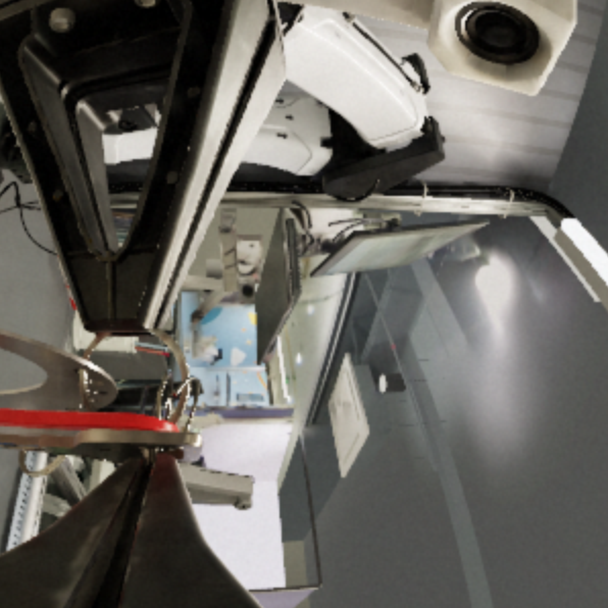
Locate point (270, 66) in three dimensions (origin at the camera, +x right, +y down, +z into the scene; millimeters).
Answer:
(-6, -55, 99)

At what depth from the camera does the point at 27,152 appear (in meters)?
0.081

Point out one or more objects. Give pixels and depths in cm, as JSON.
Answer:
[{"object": "red key tag", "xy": [143, 441], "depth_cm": 6.3}]

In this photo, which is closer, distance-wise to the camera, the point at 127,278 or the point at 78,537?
the point at 78,537

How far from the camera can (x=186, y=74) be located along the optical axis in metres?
0.080

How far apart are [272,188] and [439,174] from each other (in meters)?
0.299

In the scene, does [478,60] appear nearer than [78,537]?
No

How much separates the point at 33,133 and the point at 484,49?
0.105m

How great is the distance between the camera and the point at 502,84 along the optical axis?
3.99 inches

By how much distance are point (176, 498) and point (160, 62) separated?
8.8 cm

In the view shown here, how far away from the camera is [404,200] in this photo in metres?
0.795

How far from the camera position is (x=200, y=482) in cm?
84.9

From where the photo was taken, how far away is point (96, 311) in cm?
8.2

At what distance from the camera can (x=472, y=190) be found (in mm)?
814

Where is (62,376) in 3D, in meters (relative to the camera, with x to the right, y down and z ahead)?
(-0.049, 0.016, 0.087)

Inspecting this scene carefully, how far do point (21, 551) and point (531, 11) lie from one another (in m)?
0.118

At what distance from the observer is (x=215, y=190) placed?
92mm
